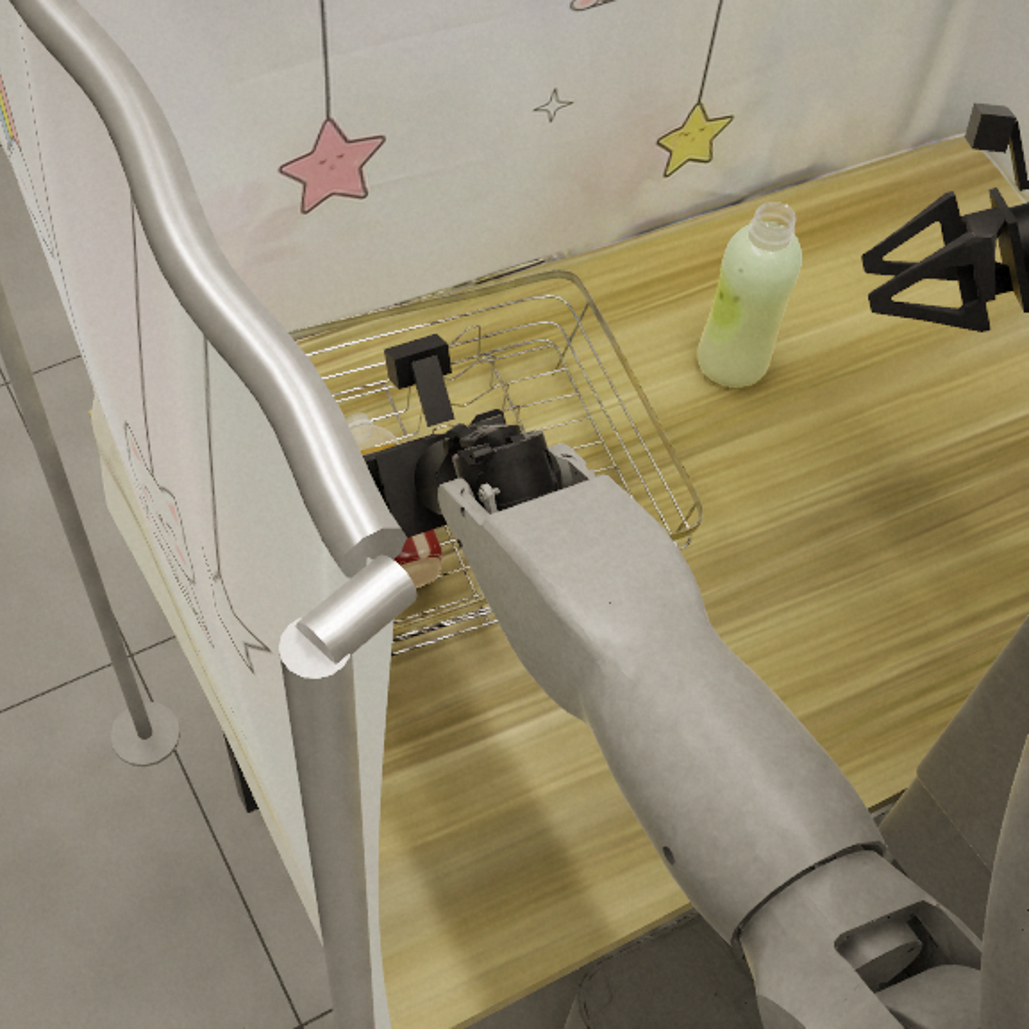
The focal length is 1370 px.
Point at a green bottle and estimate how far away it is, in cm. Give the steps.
Pixel: (756, 302)
Edges: (718, 283), (786, 305)
Size in pixels = sqrt((786 - 718)^2 + (305 - 283)^2) = 71 px
Actual size ≈ 6.5 cm
Depth = focal length * actual size / size in pixels = 1370 * 6.5 / 71 = 125.4 cm
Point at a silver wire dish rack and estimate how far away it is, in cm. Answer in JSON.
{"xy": [485, 292], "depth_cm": 128.5}
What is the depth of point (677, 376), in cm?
136.7
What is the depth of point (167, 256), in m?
0.497
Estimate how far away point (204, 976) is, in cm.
177.8
